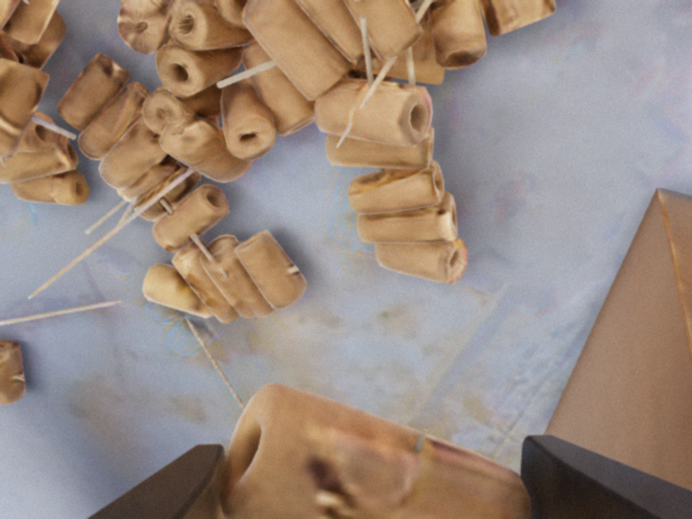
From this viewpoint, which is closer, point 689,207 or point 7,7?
point 7,7

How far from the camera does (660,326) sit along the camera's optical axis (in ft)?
0.771

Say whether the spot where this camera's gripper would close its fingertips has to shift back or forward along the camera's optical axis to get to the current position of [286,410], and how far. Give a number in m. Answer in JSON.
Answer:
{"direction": "back", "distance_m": 0.018}

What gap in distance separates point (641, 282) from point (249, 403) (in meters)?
0.216

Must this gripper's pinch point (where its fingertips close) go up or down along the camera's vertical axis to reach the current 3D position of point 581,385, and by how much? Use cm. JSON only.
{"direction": "down", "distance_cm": 2.5}

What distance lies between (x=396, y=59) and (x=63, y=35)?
0.559ft

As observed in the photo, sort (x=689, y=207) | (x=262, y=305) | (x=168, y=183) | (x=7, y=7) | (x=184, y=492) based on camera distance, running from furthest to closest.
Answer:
(x=262, y=305), (x=168, y=183), (x=689, y=207), (x=7, y=7), (x=184, y=492)

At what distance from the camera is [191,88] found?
0.285 meters

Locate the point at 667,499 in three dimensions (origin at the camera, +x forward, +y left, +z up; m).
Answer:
(0.080, -0.036, -0.027)

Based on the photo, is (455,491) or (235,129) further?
(235,129)

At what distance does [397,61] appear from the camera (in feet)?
0.902

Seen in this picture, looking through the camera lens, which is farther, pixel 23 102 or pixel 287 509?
pixel 23 102

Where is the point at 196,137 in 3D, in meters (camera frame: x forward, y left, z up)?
(0.293, 0.062, 0.051)

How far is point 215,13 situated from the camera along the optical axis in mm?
276

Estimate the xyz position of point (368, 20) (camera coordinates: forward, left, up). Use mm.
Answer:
(237, -8, 80)

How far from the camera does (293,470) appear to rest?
0.088 metres

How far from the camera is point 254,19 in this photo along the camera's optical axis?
0.259 m

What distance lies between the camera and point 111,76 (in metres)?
0.330

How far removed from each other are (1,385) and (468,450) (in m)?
0.436

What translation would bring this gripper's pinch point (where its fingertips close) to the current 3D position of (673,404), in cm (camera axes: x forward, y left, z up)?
(9.4, -9.0, -0.8)

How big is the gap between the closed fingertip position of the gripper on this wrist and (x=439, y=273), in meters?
0.196

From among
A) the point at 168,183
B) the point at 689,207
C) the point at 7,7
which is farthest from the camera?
the point at 168,183

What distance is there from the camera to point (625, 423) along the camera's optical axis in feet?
0.795

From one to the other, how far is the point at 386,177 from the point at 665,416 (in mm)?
139

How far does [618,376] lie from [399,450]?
7.85 inches

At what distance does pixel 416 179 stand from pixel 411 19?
0.065 m

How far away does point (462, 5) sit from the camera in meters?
0.253
